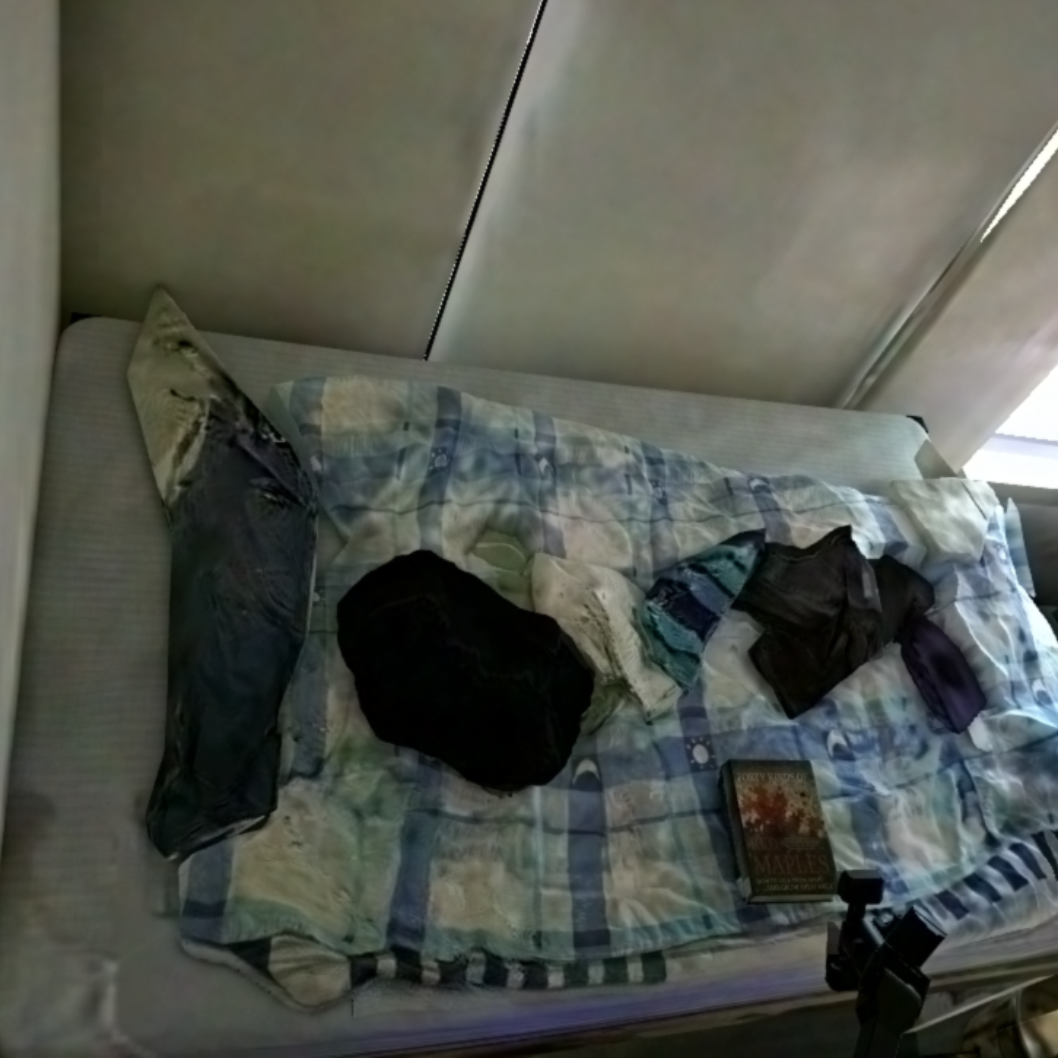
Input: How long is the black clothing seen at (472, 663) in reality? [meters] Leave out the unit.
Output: 0.5
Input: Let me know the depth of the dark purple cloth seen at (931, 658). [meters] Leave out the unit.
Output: 2.3
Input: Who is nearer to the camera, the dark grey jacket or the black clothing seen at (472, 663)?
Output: black clothing
